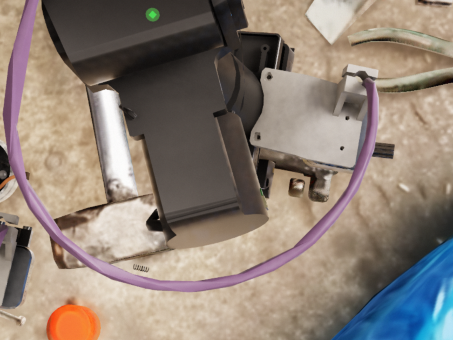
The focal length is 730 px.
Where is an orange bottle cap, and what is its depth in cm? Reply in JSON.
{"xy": [83, 321], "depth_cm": 56.8}
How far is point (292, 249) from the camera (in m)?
0.388
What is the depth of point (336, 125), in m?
0.470
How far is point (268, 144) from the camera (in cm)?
47.1
